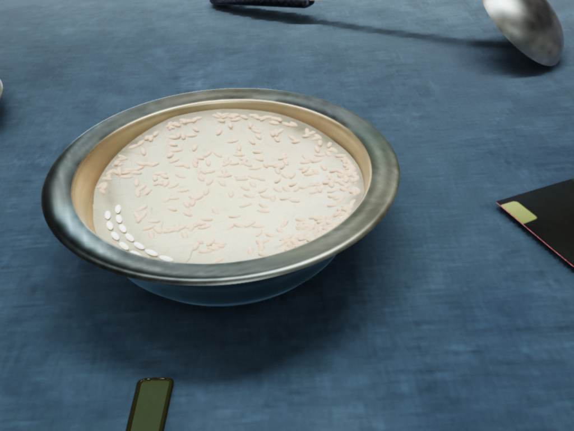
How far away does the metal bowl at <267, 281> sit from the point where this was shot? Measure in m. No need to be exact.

Roughly 0.22 metres.

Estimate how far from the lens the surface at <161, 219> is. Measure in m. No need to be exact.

Roughly 0.25 metres.

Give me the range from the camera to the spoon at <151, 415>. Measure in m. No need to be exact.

Roughly 0.20 metres.

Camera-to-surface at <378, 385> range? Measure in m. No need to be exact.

Roughly 0.21 metres.

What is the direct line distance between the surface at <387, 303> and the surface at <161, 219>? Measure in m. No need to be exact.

Roughly 0.09 metres.

